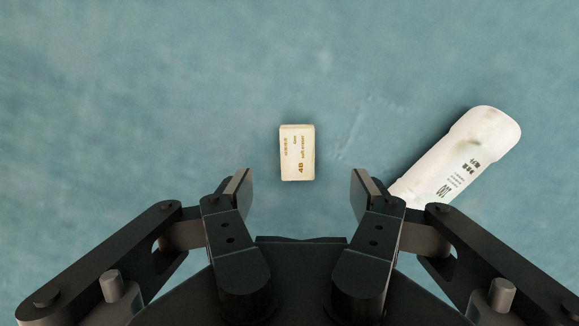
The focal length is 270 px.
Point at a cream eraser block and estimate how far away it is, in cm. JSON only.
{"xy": [299, 148], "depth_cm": 20.7}
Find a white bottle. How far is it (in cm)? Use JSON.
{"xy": [458, 161], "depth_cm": 18.4}
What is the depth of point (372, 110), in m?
0.208
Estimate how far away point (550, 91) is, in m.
0.199
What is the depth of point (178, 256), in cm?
11.1
